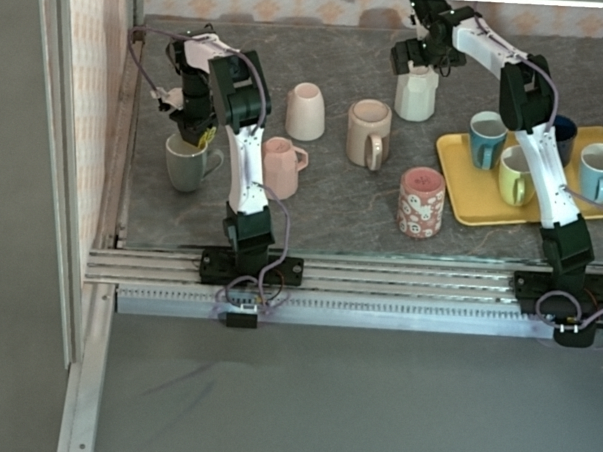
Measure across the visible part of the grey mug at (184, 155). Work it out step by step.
True size ≈ 11.3 cm
Edge pixels: (168, 138), (205, 177)
Size in the image = sqrt((205 - 168)^2 + (177 - 138)^2) = 54 px
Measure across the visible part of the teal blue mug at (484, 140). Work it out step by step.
True size ≈ 7.7 cm
Edge pixels: (468, 140), (506, 140)
Size in the image = 506 - 468 = 38 px
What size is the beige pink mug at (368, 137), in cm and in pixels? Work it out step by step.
True size ≈ 13.8 cm
Edge pixels: (366, 165), (371, 98)
Size in the image = sqrt((371 - 366)^2 + (165 - 98)^2) = 67 px
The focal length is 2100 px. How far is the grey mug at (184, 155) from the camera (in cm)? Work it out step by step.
Depth = focal length * true size / size in the image = 2100 * 11.3 / 54 = 439.4 cm
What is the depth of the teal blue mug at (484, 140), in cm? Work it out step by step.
Depth = focal length * true size / size in the image = 2100 * 7.7 / 38 = 425.5 cm
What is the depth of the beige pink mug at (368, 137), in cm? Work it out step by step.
Depth = focal length * true size / size in the image = 2100 * 13.8 / 67 = 432.5 cm
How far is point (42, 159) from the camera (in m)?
5.427
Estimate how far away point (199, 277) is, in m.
4.068
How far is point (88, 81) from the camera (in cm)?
390.4
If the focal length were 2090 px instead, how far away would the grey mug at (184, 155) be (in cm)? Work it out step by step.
Depth = focal length * true size / size in the image = 2090 * 11.3 / 54 = 437.4 cm
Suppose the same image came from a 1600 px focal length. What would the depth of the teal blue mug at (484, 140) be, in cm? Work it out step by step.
Depth = focal length * true size / size in the image = 1600 * 7.7 / 38 = 324.2 cm
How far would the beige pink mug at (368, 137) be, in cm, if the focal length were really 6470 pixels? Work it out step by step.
Depth = focal length * true size / size in the image = 6470 * 13.8 / 67 = 1332.6 cm
